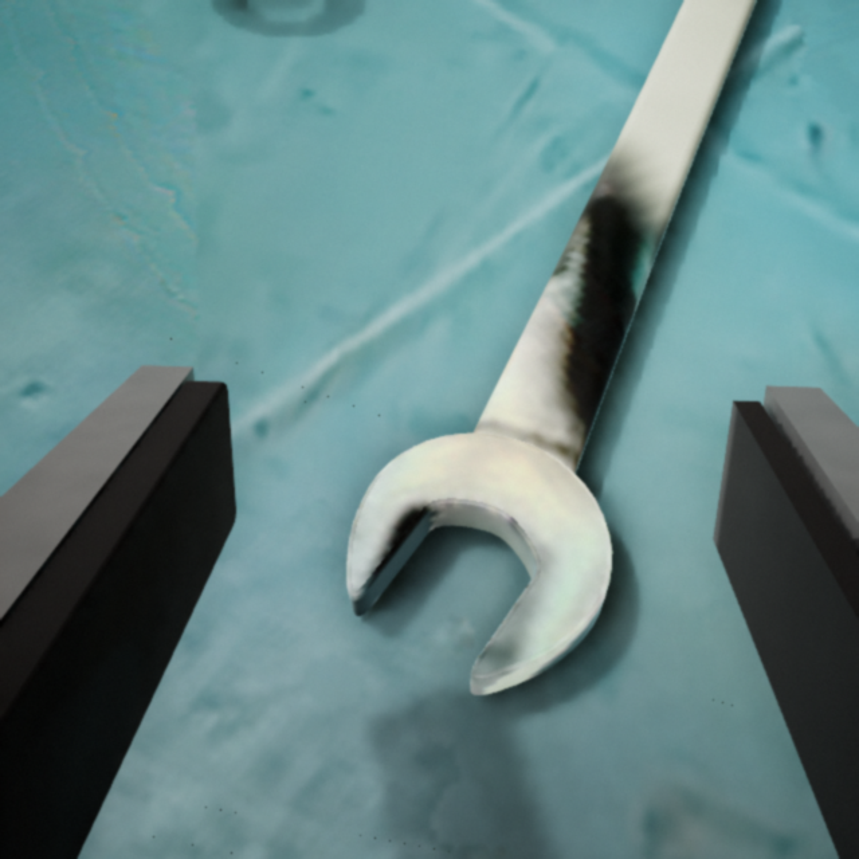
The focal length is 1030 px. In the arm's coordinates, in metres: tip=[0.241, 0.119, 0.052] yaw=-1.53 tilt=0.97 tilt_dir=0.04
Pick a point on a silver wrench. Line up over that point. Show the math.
Silver wrench: at (563, 544)
Going straight down, the gripper lands at: (468, 615)
Gap right in the image ≈ 0.010 m
Gap up in the image ≈ 0.006 m
Image right, in the arm's axes = (cos(yaw), sin(yaw)) = (cos(-1.53), sin(-1.53)) = (0.041, -0.999)
Image up, in the arm's axes = (-sin(yaw), cos(yaw)) = (0.999, 0.041)
Move = gap right * image right + gap up * image up = 0.010 * (0.041, -0.999) + 0.006 * (0.999, 0.041) = (0.006, -0.010) m
New position = tip + move = (0.241, 0.119) + (0.006, -0.010) = (0.247, 0.109) m
Length of the move = sqrt(0.006^2 + (-0.010)^2) = 0.012 m
Lined up to begin with (within 0.02 m)? 0.012 < 0.02, so yes
